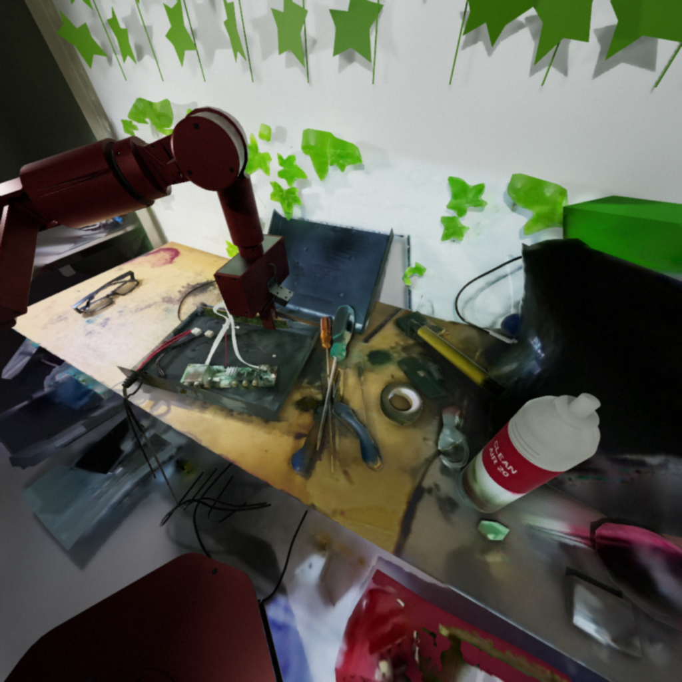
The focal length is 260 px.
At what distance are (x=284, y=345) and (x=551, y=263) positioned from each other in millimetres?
430

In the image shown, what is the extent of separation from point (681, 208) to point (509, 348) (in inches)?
10.89

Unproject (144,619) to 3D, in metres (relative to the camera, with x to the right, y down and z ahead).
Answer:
(-0.443, 0.629, 0.596)

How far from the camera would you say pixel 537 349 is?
16.20 inches

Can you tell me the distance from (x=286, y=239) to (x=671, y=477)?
69.4 centimetres

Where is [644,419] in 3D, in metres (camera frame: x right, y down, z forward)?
(0.342, 0.089, 0.297)

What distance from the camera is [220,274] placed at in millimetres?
370

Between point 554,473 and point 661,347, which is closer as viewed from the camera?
point 554,473

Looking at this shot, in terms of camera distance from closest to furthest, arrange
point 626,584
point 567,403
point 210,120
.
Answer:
point 567,403
point 210,120
point 626,584

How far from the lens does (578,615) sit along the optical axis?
24.6 centimetres

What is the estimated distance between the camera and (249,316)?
0.411m

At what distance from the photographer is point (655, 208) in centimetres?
27.9

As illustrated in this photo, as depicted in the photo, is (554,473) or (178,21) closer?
(554,473)

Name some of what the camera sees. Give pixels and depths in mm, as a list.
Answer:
- black eyeglasses (92, 308): 584 mm
- small grey box (600, 615): 245 mm

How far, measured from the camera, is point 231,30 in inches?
15.51

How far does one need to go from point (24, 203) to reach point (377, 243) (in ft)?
1.627

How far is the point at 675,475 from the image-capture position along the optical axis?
29.4cm

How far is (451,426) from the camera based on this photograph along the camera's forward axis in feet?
1.263
